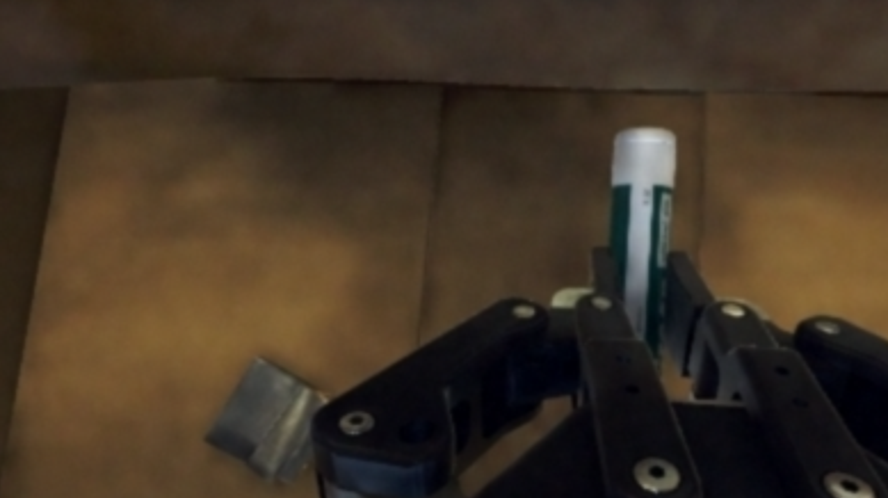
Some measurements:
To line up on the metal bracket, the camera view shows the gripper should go down.
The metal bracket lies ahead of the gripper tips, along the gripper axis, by 0.3 inches.
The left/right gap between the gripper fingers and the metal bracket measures 5.6 inches left.
